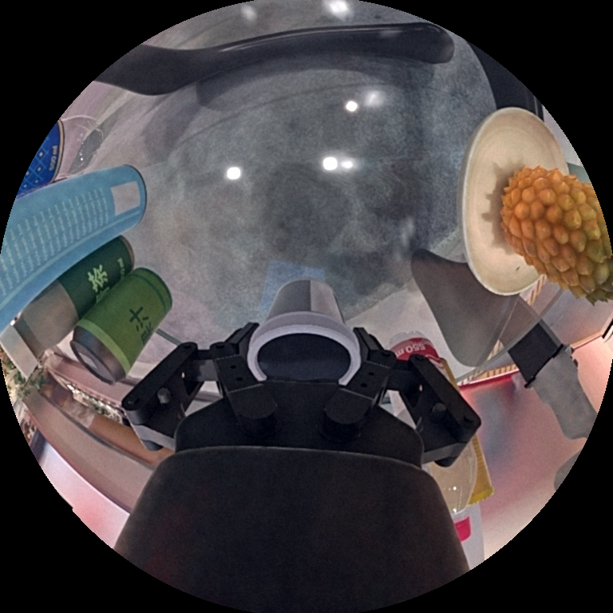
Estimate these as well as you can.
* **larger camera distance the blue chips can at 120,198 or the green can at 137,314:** the green can
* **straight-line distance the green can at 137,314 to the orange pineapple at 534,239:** 0.335 metres
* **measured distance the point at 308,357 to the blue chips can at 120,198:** 0.189 metres
